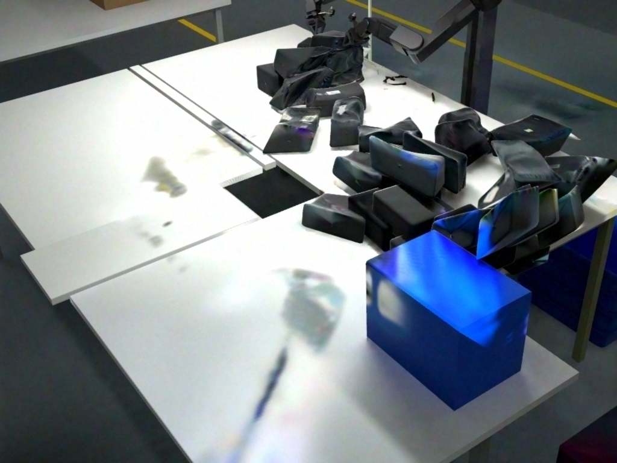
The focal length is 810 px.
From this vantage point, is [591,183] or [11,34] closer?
[591,183]

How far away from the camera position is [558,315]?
363.0 centimetres

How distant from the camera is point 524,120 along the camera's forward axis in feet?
11.063

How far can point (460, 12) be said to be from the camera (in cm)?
343.8

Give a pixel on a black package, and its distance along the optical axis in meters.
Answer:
[288,136], 3.374 meters

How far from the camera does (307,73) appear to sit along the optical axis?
3.717m

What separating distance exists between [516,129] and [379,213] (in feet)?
2.791

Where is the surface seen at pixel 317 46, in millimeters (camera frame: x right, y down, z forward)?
(45, -885, 3848)

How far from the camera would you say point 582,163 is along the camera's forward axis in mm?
2834

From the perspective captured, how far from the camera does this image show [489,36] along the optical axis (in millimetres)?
3743

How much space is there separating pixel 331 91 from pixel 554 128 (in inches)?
39.41

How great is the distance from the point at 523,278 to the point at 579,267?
35.6cm

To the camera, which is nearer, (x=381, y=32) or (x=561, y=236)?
(x=561, y=236)

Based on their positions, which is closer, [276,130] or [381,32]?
[276,130]

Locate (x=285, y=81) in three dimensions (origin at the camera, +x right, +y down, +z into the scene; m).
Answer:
(-0.105, -0.679, 3.653)

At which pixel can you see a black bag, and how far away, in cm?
(285, 95), 363.9 cm

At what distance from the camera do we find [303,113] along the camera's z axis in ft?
11.490

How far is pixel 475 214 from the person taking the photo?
2404mm

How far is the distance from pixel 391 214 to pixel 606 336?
1334 mm
